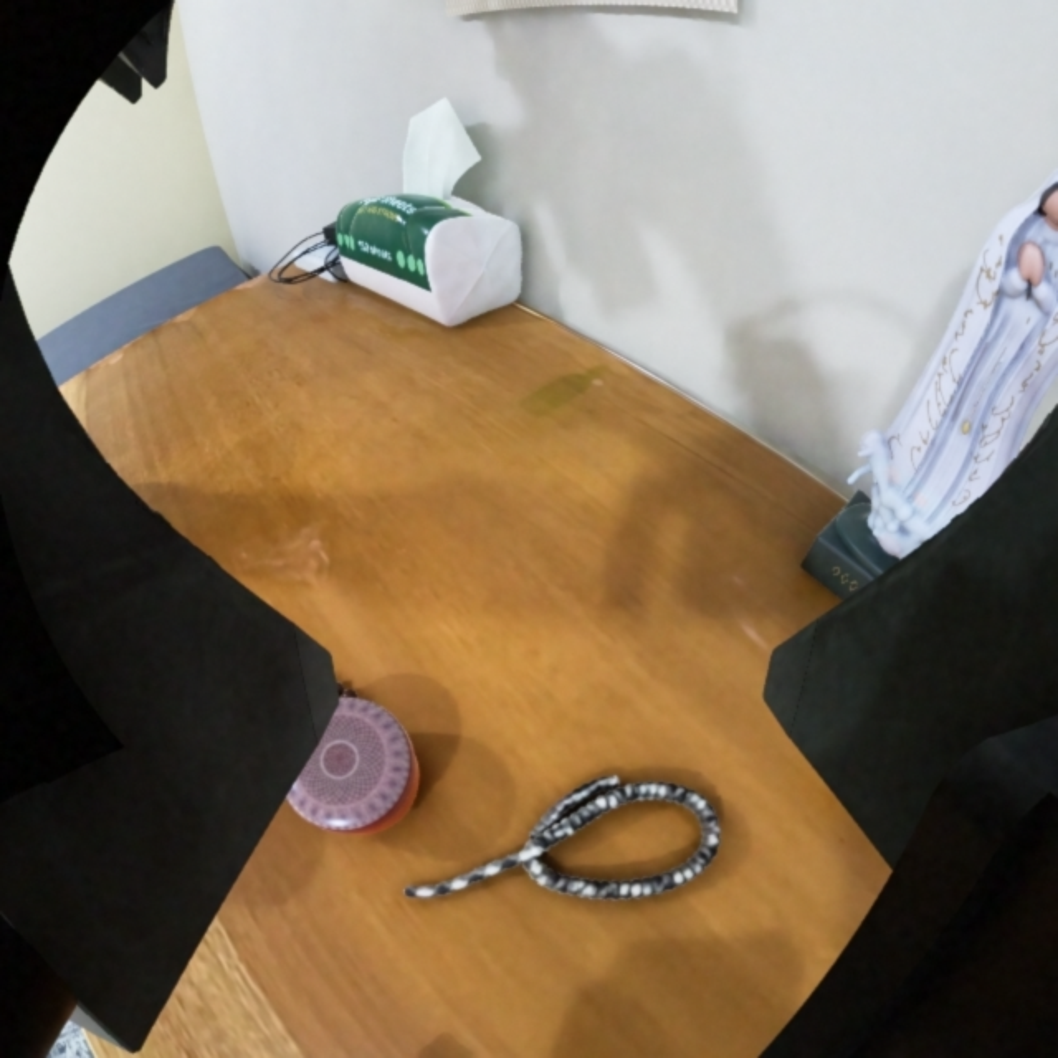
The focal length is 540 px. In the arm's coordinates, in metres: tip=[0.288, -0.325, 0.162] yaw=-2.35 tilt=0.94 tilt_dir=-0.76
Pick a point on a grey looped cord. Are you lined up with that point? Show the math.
Grey looped cord: pixel (587, 888)
Spot straight below the gripper: (551, 809)
Offset right in the image ≈ 0.015 m
Offset up in the image ≈ -0.038 m
Image right, in the arm's axes = (cos(yaw), sin(yaw)) = (cos(-2.35), sin(-2.35)) = (-0.703, -0.711)
Image up, in the arm's axes = (-sin(yaw), cos(yaw)) = (0.711, -0.703)
Move = offset right × image right + offset up × image up = 0.015 × (-0.703, -0.711) + (-0.038) × (0.711, -0.703) = (-0.038, 0.016) m
Target = tip + move = (0.288, -0.325) + (-0.038, 0.016) = (0.250, -0.309) m
Distance to move = √((-0.038)² + 0.016²) = 0.041 m
Lined up (within 0.02 m)? 0.041 ≥ 0.02, so no
